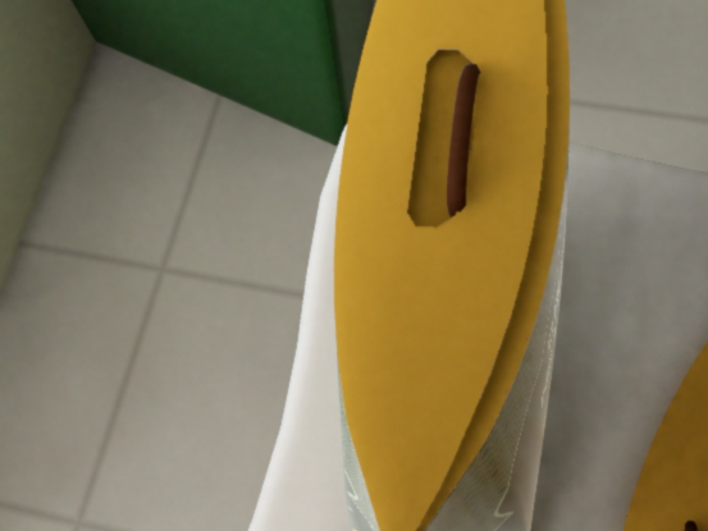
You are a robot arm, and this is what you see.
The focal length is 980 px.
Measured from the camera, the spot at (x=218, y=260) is 115.1 centimeters away.
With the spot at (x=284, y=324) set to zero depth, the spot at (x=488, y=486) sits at -95.7 centimeters.
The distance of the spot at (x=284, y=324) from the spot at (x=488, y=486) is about 96.3 centimeters.
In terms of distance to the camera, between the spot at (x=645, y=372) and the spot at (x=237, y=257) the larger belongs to the spot at (x=237, y=257).
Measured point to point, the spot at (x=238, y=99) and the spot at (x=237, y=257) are 20.1 centimeters apart.
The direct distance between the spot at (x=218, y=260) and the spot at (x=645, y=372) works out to 90.4 centimeters.
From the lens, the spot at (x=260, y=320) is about 111.4 centimeters away.
